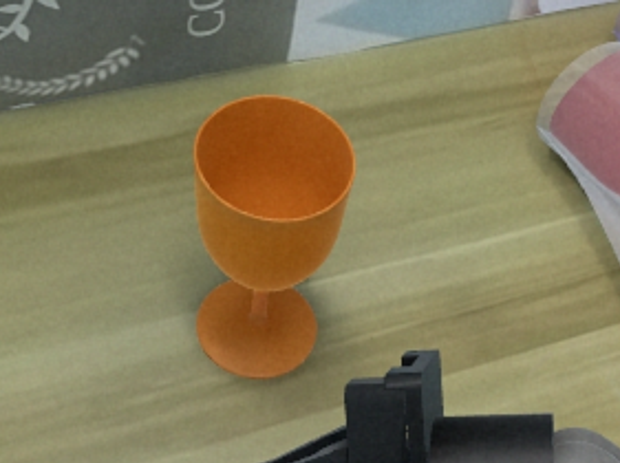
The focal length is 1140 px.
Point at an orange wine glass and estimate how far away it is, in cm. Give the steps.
Position in the image: (261, 188)
Opposite edges: (201, 237), (337, 237)
Size in pixels = 337 - 201 = 136 px
True size ≈ 7.2 cm
Distance = focal length * true size / size in pixels = 1140 * 7.2 / 136 = 60.4 cm
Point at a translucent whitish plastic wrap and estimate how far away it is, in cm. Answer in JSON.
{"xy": [614, 126], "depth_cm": 77.3}
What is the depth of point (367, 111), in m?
0.830
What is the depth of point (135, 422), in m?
0.677
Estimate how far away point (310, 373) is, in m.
0.717
